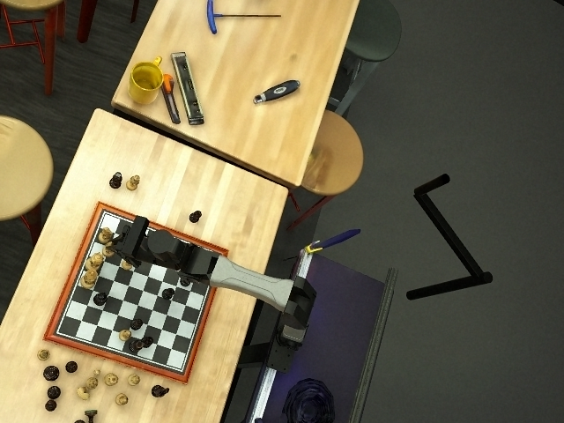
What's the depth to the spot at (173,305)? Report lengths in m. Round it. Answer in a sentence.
The spot at (173,305) sits 1.7 metres from the camera.
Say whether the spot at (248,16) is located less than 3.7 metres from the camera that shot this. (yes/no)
Yes.
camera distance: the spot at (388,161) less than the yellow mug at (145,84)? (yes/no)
No.
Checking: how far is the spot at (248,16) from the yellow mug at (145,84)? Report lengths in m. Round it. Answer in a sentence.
In the real scene, the spot at (248,16) and the yellow mug at (145,84) are separated by 0.4 metres, point to point.
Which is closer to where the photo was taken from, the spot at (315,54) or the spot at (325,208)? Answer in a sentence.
Between the spot at (325,208) and the spot at (315,54), the nearer to the camera turns out to be the spot at (315,54).
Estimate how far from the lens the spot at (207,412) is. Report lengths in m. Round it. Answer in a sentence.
The spot at (207,412) lies at roughly 1.7 metres from the camera.
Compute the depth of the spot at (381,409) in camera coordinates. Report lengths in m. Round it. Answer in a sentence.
The camera sees the spot at (381,409) at a depth of 2.9 metres.
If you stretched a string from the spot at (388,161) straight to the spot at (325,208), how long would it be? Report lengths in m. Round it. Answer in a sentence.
The spot at (388,161) and the spot at (325,208) sit about 0.4 metres from each other.
